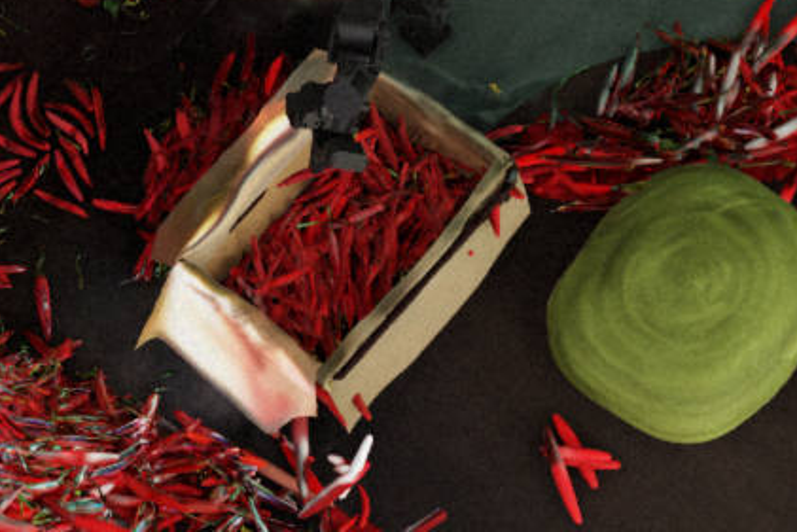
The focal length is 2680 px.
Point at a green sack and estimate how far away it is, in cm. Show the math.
Location: (690, 330)
Opposite edges: (615, 414), (770, 189)
Size in pixels = sqrt((770 - 615)**2 + (414 - 189)**2) = 273 px
Actual size ~ 43.1 cm
Distance = focal length * actual size / size in pixels = 2680 * 43.1 / 273 = 423.1 cm
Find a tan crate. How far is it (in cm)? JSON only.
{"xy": [264, 349], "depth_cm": 396.7}
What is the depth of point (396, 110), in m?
4.217
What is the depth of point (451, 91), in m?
4.402
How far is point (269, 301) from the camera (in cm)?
408.2
